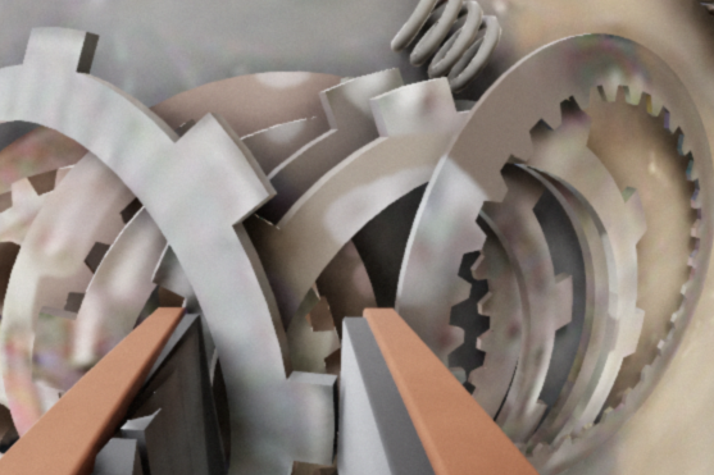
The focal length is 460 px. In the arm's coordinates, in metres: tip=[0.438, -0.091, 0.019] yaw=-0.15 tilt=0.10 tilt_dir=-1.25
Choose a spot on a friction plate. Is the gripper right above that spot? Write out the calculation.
Friction plate: at (307, 231)
Going straight down, the gripper lands at: (275, 354)
Error right in the image ≈ 0.005 m
Error up in the image ≈ 0.023 m
Image right, in the arm's axes = (cos(yaw), sin(yaw)) = (cos(-0.15), sin(-0.15)) = (0.989, -0.149)
Image up, in the arm's axes = (-sin(yaw), cos(yaw)) = (0.149, 0.989)
Move = error right × image right + error up × image up = 0.005 × (0.989, -0.149) + 0.023 × (0.149, 0.989) = (0.008, 0.022) m
Target = tip + move = (0.438, -0.091) + (0.008, 0.022) = (0.446, -0.069) m
Distance to move = √(0.008² + 0.022²) = 0.023 m
Lined up (within 0.02 m)? 0.023 ≥ 0.02, so no
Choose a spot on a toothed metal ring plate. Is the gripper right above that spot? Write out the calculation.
Toothed metal ring plate: at (446, 208)
Going straight down, the gripper lands at: (275, 354)
Error right in the image ≈ 0.027 m
Error up in the image ≈ 0.025 m
Image right, in the arm's axes = (cos(yaw), sin(yaw)) = (cos(-0.15), sin(-0.15)) = (0.989, -0.149)
Image up, in the arm's axes = (-sin(yaw), cos(yaw)) = (0.149, 0.989)
Move = error right × image right + error up × image up = 0.027 × (0.989, -0.149) + 0.025 × (0.149, 0.989) = (0.030, 0.021) m
Target = tip + move = (0.438, -0.091) + (0.030, 0.021) = (0.468, -0.070) m
Distance to move = √(0.030² + 0.021²) = 0.037 m
Lined up (within 0.02 m)? 0.037 ≥ 0.02, so no
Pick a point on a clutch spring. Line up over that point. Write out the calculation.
Clutch spring: at (464, 63)
Going straight down, the gripper lands at: (275, 354)
Error right in the image ≈ 0.038 m
Error up in the image ≈ 0.052 m
Image right, in the arm's axes = (cos(yaw), sin(yaw)) = (cos(-0.15), sin(-0.15)) = (0.989, -0.149)
Image up, in the arm's axes = (-sin(yaw), cos(yaw)) = (0.149, 0.989)
Move = error right × image right + error up × image up = 0.038 × (0.989, -0.149) + 0.052 × (0.149, 0.989) = (0.045, 0.046) m
Target = tip + move = (0.438, -0.091) + (0.045, 0.046) = (0.483, -0.045) m
Distance to move = √(0.045² + 0.046²) = 0.064 m
Lined up to begin with (within 0.02 m)? 0.064 ≥ 0.02, so no
